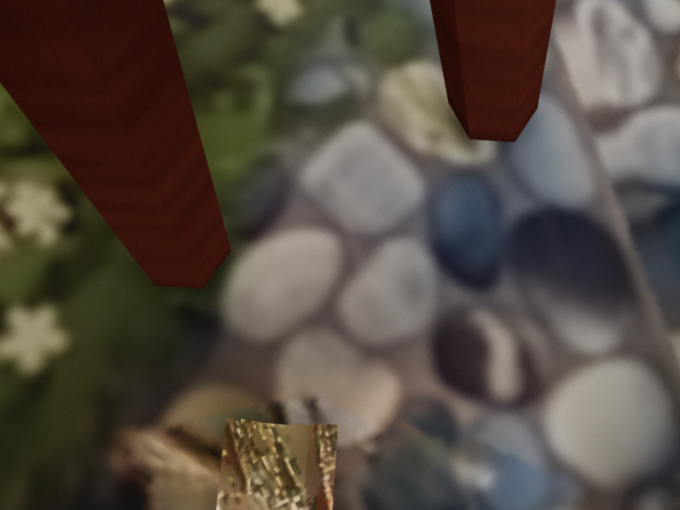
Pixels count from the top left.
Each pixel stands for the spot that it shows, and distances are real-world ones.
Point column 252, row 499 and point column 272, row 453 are 1.6 cm apart.
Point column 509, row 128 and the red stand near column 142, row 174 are 14.4 cm apart.
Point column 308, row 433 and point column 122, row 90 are 13.2 cm apart.
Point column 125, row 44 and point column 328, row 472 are 14.7 cm apart.
